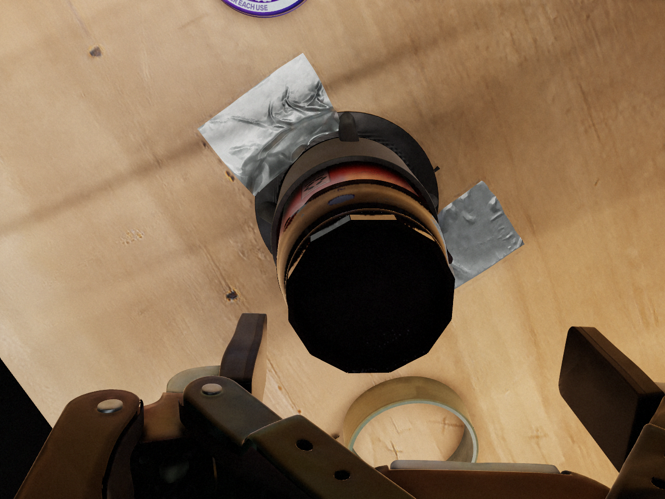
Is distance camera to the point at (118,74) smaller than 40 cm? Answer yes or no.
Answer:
yes
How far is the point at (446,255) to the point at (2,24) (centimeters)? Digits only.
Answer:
25.5
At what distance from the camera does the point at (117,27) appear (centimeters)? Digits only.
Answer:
29.1
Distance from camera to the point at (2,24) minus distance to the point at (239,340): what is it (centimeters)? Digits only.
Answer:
15.1
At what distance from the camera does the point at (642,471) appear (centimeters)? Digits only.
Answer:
8.8
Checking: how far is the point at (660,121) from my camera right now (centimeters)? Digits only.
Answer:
31.8
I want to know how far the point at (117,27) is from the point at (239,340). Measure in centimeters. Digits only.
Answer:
22.5
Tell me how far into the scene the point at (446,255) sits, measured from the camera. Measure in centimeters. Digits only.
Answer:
21.5
